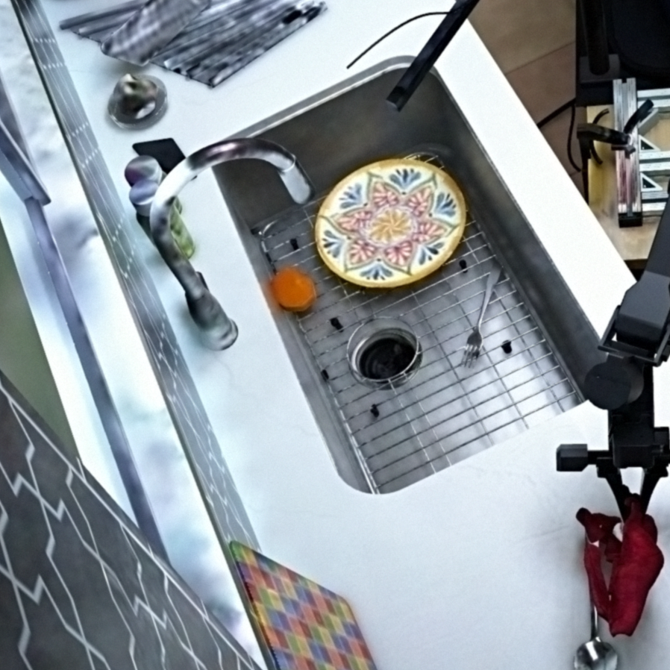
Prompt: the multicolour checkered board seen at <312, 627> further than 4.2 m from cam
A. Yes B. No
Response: B. No

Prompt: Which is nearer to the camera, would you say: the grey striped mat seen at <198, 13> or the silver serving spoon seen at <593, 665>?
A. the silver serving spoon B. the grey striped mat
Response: A. the silver serving spoon

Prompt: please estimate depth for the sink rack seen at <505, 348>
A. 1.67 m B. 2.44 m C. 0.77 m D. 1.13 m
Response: B. 2.44 m

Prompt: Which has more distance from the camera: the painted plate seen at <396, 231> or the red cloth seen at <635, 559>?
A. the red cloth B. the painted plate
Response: B. the painted plate

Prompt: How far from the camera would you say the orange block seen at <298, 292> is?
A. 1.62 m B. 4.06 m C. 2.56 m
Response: C. 2.56 m

